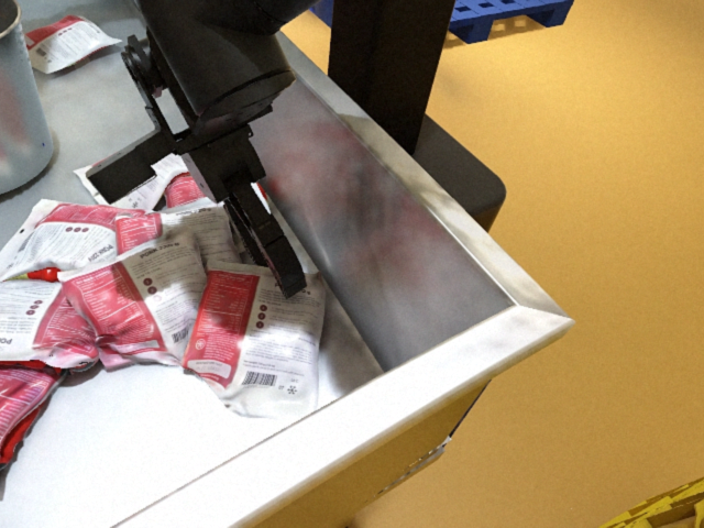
**please estimate depth for the surface at column 145, row 387
[millimetres] Leave out the unit.**
465

**closer to camera: the packet seen at column 248, row 310 or the surface at column 295, row 215?**
packet seen at column 248, row 310

**So how far away from us is the surface at column 100, row 273 in this picture (millimetres)? Leave out the unit.**
480

**How much distance separates the camera from the surface at column 399, row 177 (millimetres)? Leave out the unit.**
350

**Camera-to-surface at column 464, row 99 range (millimetres)? Leave out the unit.**
1921

**how far away is the packet seen at column 248, row 310 from the surface at column 100, row 273
[millimetres] Leave out the unit.**
158

